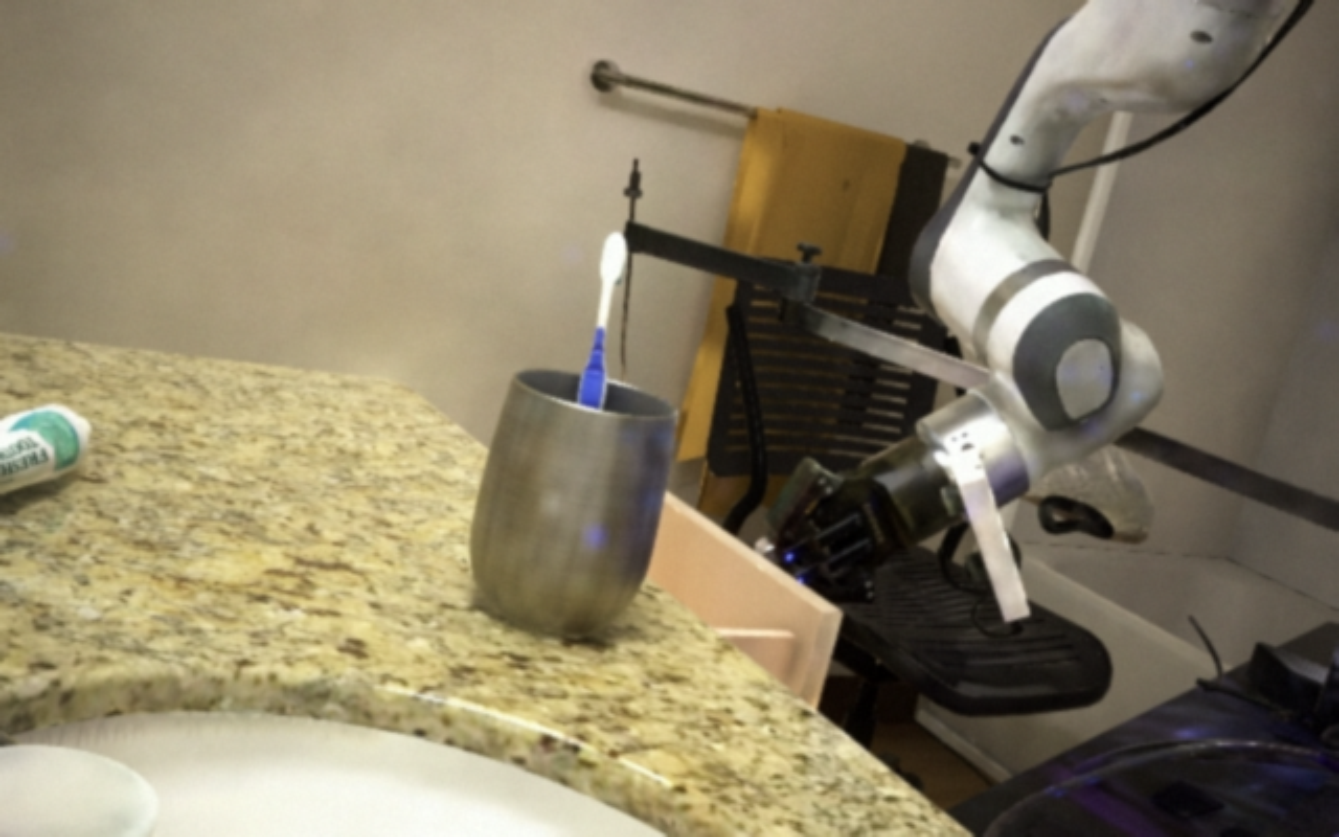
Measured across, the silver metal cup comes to 3.3in.
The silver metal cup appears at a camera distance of 27.7in.
